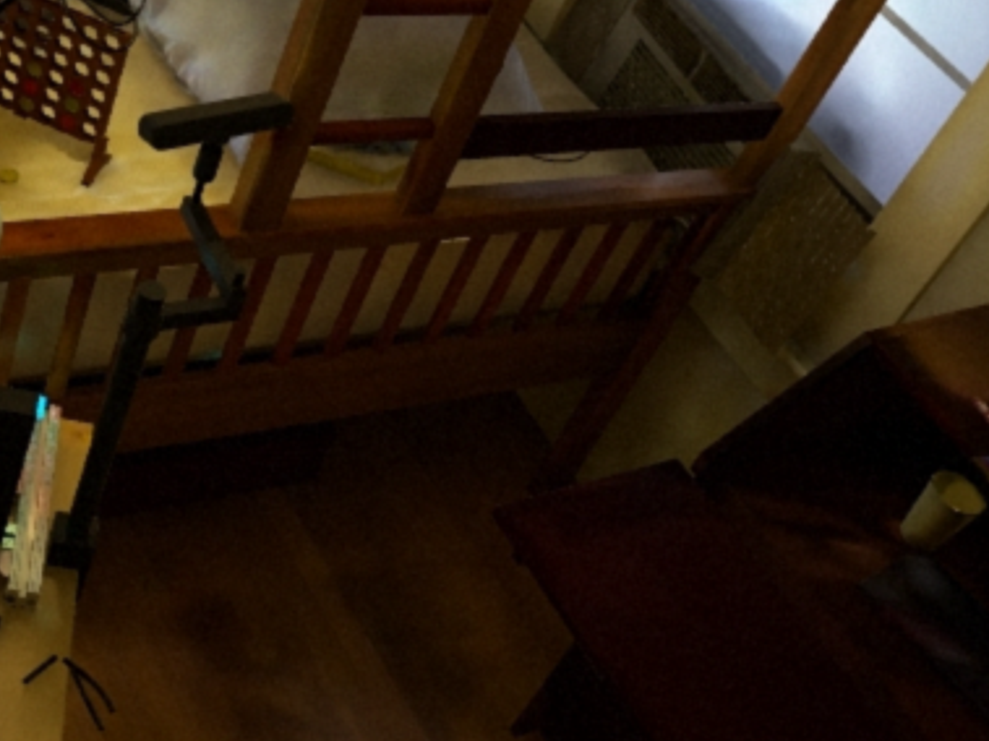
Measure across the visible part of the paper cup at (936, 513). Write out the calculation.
True span ≈ 13.2 cm
Endpoints: (908, 542), (970, 480)
Span in pixels = √((970 − 908)² + (542 − 480)²) = 88 px
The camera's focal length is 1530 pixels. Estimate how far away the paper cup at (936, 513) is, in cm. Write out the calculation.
Depth = focal length × true span ÷ span in pixels = 1530 × 13.2 ÷ 88 = 229.5 cm
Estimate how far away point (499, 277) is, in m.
2.647
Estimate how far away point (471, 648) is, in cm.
298.7
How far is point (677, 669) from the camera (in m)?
2.045
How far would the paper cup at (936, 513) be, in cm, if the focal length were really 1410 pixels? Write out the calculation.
Depth = focal length × true span ÷ span in pixels = 1410 × 13.2 ÷ 88 = 211.5 cm
